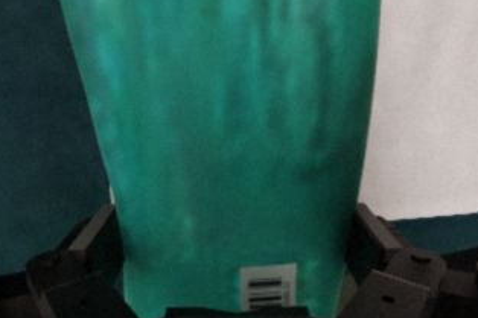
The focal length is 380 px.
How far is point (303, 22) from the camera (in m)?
0.10
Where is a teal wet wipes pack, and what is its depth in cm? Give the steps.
Pixel: (261, 92)
Edges: (70, 39), (380, 27)
Size in the image = sqrt((380 - 70)^2 + (39 - 27)^2) = 310 px
Actual size ≈ 8.5 cm
Depth = focal length * actual size / size in the image = 380 * 8.5 / 310 = 10.4 cm
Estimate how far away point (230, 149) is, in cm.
11.3
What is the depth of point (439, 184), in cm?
20.7
